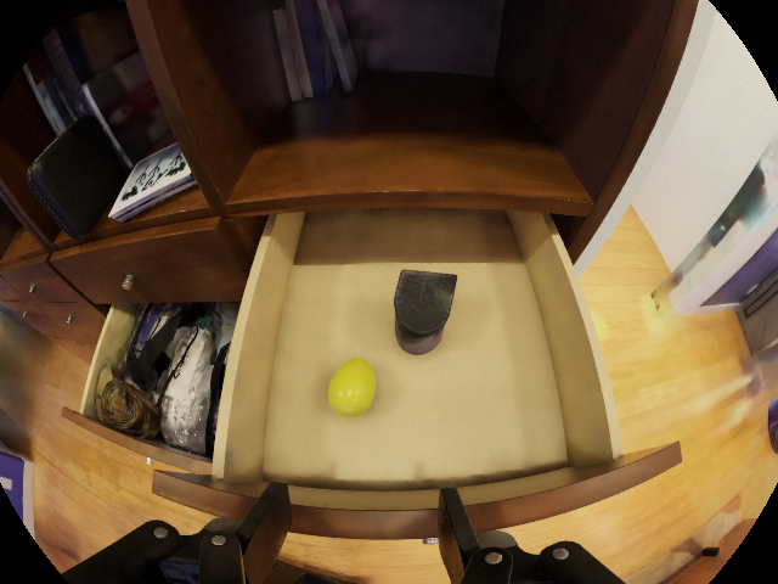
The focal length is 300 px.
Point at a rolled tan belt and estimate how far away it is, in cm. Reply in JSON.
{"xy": [137, 402], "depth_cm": 29.4}
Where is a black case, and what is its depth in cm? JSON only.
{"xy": [80, 158], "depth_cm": 18.1}
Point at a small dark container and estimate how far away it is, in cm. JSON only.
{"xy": [417, 325], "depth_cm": 23.8}
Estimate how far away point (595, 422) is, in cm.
18.5
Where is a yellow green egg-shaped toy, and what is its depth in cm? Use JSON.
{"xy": [347, 386], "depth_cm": 22.5}
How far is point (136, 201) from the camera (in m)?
0.211
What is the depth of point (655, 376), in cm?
113.7
